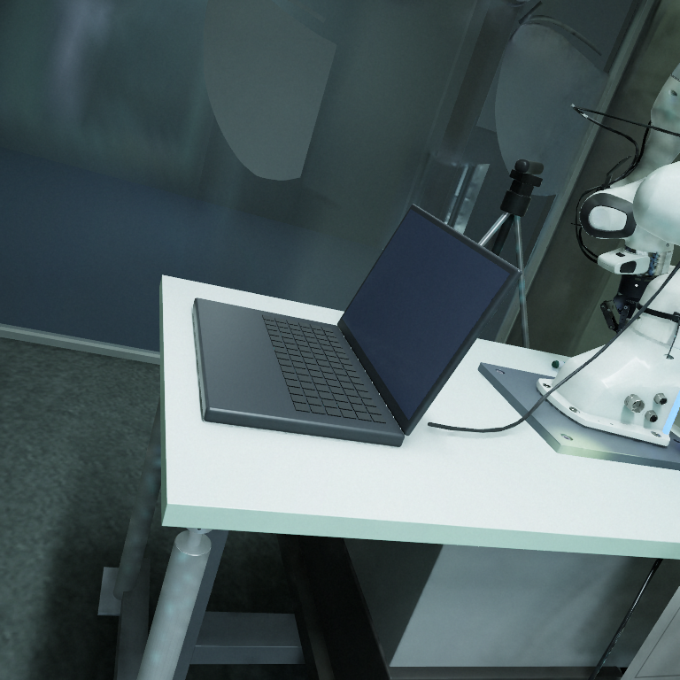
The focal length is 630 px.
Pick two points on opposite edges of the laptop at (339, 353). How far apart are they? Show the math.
Actual size: about 36.5 cm
Edge pixels: (202, 413), (520, 276)
Size in pixels = sqrt((520 - 202)^2 + (413 - 276)^2) = 346 px
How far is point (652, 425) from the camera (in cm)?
96.3
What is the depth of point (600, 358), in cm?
97.2
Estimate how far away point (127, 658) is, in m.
1.066
